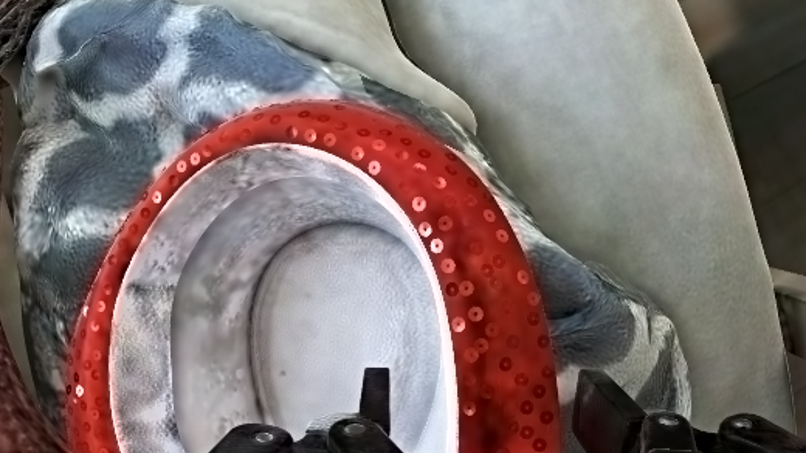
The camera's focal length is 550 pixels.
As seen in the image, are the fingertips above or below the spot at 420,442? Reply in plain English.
In the image, the fingertips are above the spot at 420,442.
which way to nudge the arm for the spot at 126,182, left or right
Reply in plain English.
In this image, the spot at 126,182 sits on the gripper's left.
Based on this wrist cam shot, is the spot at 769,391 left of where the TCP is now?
No.
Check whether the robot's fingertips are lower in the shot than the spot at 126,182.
Yes.
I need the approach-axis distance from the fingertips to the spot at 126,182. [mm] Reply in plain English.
Projected onto the approach axis, the distance from the fingertips to the spot at 126,182 comes to 156 millimetres.
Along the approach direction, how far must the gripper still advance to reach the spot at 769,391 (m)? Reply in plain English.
The approach-axis offset between the TCP and the spot at 769,391 is 0.227 metres.
